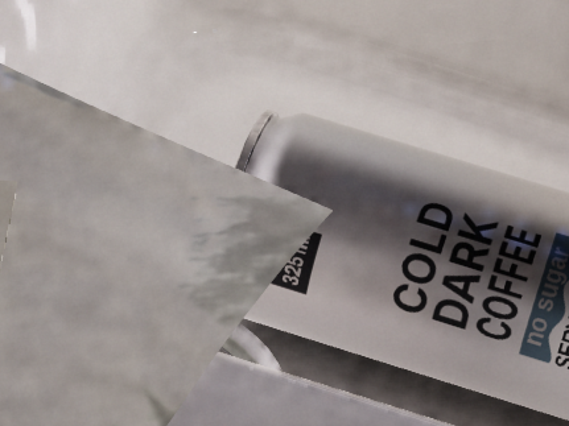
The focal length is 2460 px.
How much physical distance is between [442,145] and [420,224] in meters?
0.11

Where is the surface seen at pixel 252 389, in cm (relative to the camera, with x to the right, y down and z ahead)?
(-0.5, 2.6, 36.5)

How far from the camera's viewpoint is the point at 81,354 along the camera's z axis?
366 millimetres

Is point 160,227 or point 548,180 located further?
point 548,180

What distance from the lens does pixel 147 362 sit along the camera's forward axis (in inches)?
14.45

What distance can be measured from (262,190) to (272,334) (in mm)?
256

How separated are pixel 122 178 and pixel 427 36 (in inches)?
13.43

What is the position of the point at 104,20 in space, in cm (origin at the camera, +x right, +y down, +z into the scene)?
(-5.0, -5.4, 68.9)

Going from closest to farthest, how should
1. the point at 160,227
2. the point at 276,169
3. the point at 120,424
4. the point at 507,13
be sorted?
the point at 120,424
the point at 160,227
the point at 276,169
the point at 507,13

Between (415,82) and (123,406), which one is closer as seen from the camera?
(123,406)

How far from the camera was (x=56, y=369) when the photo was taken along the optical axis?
1.191ft

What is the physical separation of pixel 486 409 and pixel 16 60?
0.15 metres

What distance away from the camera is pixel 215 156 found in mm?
712

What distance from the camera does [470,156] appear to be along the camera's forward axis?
72.6 cm

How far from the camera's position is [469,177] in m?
0.63

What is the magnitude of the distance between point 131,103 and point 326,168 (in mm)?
106

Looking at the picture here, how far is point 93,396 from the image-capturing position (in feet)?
1.18

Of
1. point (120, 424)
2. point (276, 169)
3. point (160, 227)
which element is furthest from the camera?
point (276, 169)

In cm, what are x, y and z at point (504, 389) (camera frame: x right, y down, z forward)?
(5.6, 4.5, 62.9)

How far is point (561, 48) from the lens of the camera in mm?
717

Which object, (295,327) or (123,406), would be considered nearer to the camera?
(123,406)

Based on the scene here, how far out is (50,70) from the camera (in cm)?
65.8

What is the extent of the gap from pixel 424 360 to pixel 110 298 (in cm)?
26.2
